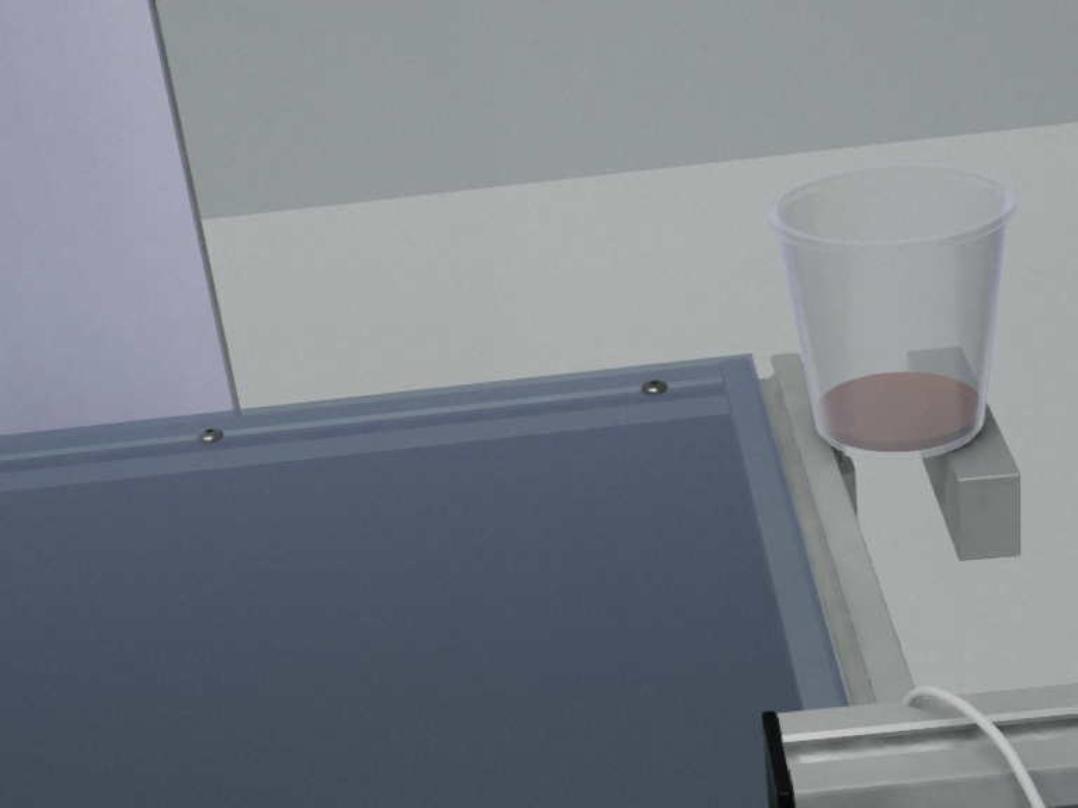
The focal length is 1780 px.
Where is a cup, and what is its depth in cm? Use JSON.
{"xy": [921, 233], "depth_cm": 59.3}
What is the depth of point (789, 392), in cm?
62.4
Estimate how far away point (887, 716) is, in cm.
38.6
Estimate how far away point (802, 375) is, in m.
0.64
